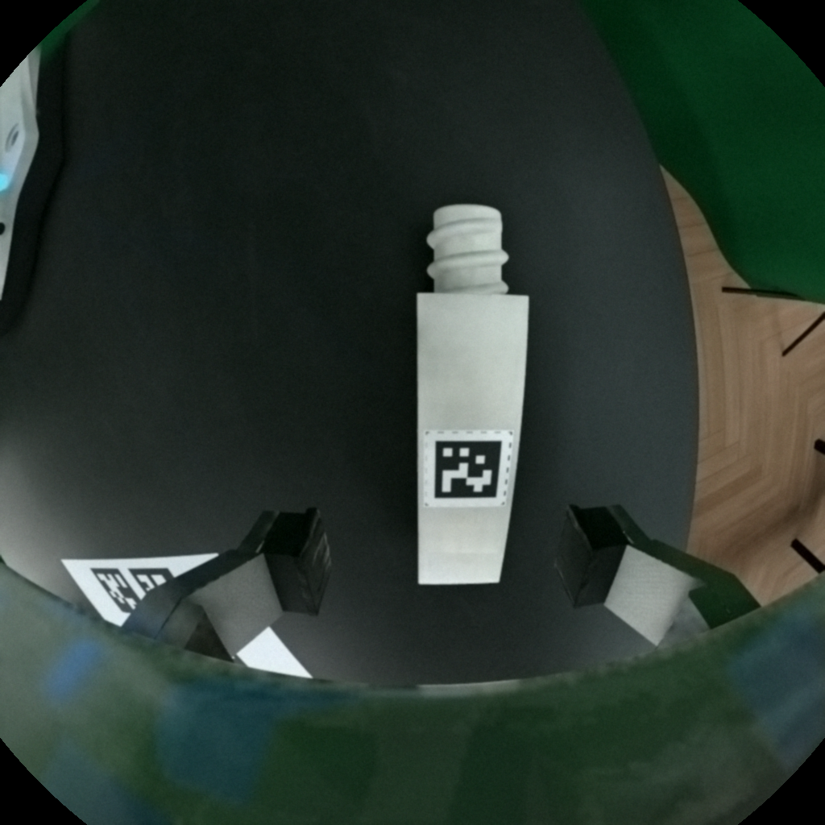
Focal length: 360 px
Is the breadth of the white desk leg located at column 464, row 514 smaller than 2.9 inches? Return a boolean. True
